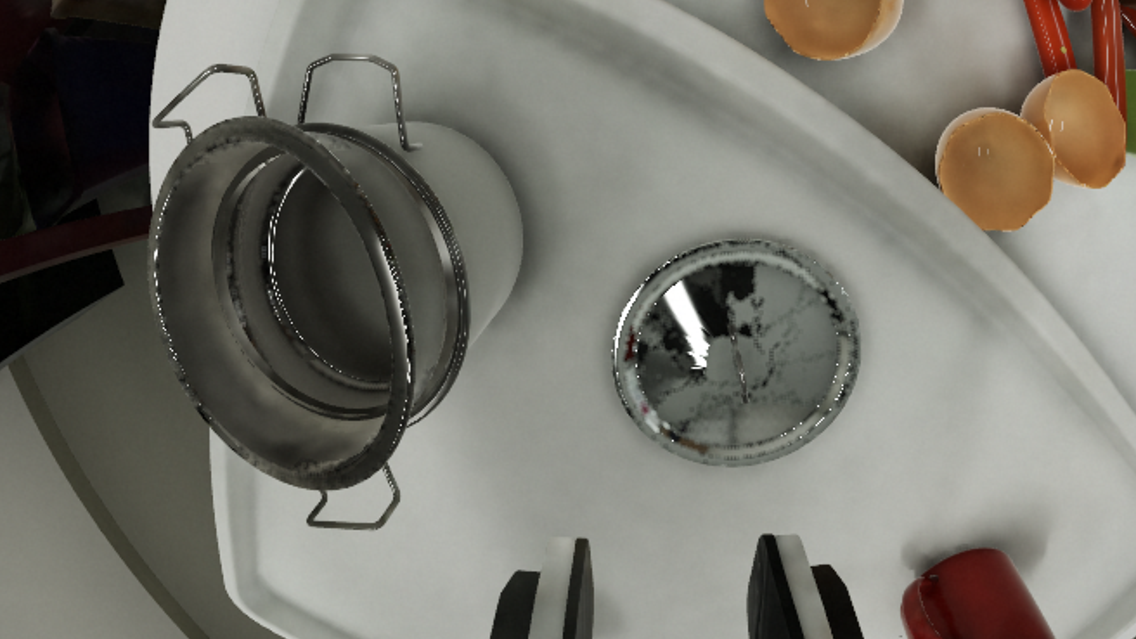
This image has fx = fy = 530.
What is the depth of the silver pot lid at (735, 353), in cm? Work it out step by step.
Actual size ≈ 10.0 cm
Endpoints: (611, 353), (861, 353)
Apparent size = 861 - 611 = 250 px
Depth = focal length × actual size / apparent size = 530 × 10.0 / 250 = 21.2 cm
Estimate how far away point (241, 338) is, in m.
0.138
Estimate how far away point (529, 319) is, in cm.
20.3
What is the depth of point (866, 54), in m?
0.148
